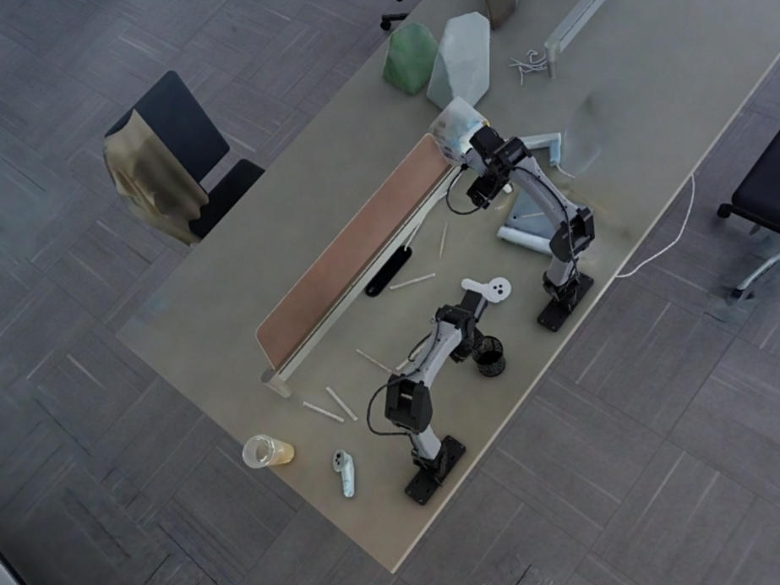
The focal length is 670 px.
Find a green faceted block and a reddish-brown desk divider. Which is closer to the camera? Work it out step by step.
Green faceted block: pixel (411, 51), depth ~ 236.3 cm
Reddish-brown desk divider: pixel (294, 335), depth ~ 192.8 cm
Depths: 192.8 < 236.3
Closer to the camera: reddish-brown desk divider
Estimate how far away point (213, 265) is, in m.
2.322
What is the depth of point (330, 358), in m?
2.075
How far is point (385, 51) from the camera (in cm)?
255.0
